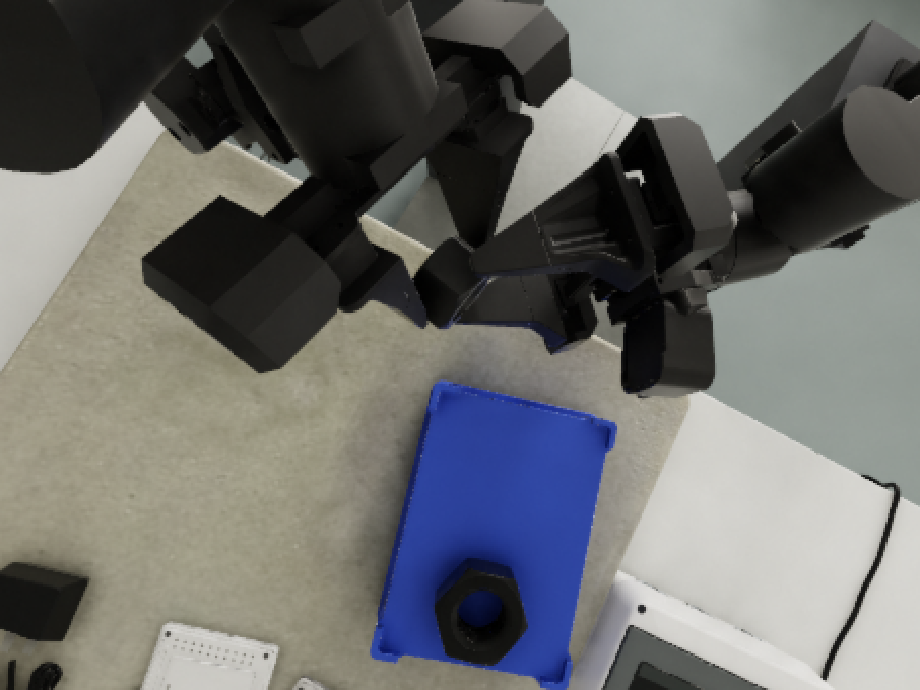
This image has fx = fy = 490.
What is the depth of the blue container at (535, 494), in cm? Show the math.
Actual size ≈ 14.7 cm
Edges: (400, 518), (586, 555)
Size in the image = √((586 − 400)² + (555 − 518)²) = 190 px
Depth = focal length × actual size / size in the image = 490 × 14.7 / 190 = 37.9 cm
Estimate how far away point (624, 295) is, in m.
0.296
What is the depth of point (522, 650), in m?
0.342
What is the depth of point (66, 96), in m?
0.071
